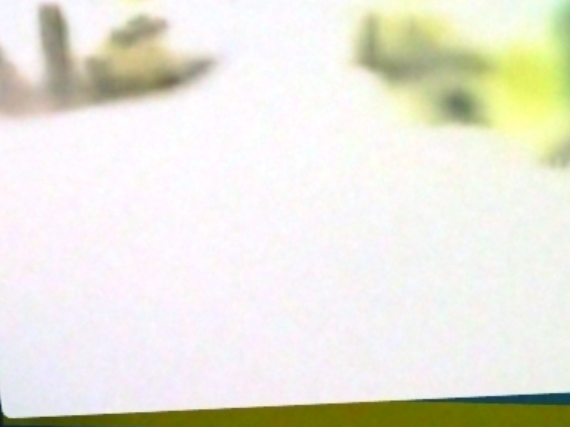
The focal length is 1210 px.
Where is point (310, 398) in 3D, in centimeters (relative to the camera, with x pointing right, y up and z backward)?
(1.6, -12.2, -81.4)

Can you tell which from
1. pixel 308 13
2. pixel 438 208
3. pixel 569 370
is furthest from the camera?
pixel 569 370

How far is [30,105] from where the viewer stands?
72.4 cm

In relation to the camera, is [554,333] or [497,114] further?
[554,333]

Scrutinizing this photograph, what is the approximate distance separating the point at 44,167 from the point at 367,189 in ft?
0.656

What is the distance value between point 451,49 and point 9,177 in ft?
0.922

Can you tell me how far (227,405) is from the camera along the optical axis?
81.6 cm

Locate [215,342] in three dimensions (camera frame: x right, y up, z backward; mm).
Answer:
(-45, -84, -795)

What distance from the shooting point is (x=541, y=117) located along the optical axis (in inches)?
28.90

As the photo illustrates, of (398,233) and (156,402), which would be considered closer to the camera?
(398,233)

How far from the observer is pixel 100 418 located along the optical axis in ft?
4.193

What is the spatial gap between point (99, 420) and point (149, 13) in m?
0.677

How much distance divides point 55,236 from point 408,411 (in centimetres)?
61.6

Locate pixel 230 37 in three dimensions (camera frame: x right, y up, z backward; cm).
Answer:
(-3.2, 10.4, -70.9)

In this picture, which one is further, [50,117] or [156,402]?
[156,402]

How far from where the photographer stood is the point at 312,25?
2.321 feet

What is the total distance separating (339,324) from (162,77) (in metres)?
0.201

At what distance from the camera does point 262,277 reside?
2.546 ft

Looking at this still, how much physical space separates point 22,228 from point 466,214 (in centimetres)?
27.8

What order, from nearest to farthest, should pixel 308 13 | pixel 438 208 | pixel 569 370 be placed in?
pixel 308 13, pixel 438 208, pixel 569 370

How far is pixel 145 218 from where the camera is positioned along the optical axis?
757mm

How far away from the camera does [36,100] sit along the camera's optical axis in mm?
723

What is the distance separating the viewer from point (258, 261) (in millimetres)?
771
